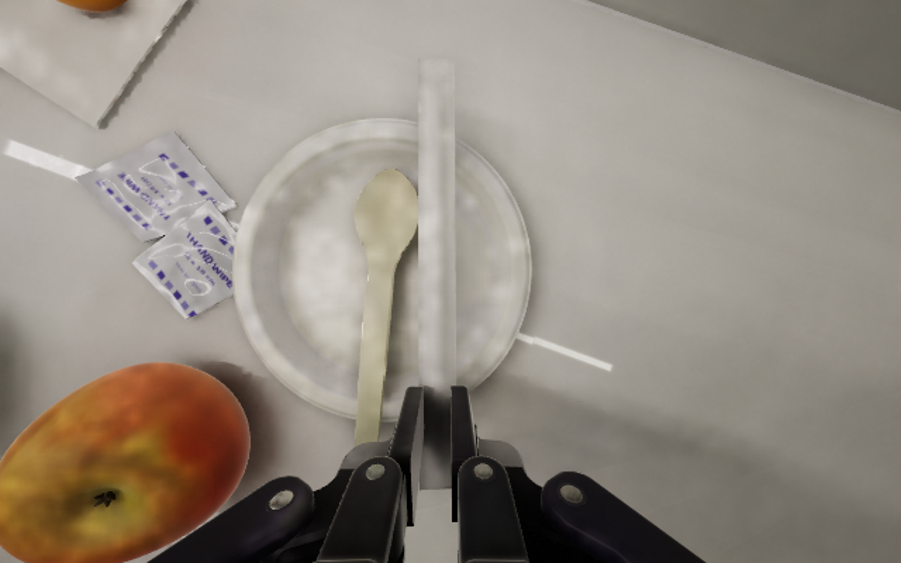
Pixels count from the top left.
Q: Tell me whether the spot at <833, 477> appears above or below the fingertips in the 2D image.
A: Below.
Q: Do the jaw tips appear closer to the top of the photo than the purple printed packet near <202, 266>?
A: No.
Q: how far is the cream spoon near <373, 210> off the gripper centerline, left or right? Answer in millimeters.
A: Left: 37 millimetres.
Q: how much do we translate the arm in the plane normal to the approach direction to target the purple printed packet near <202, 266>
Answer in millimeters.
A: Left: 131 millimetres, up: 50 millimetres.
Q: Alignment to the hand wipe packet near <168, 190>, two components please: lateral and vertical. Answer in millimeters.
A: Left: 151 millimetres, up: 92 millimetres.
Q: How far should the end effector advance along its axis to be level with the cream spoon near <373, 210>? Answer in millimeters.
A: 57 millimetres.
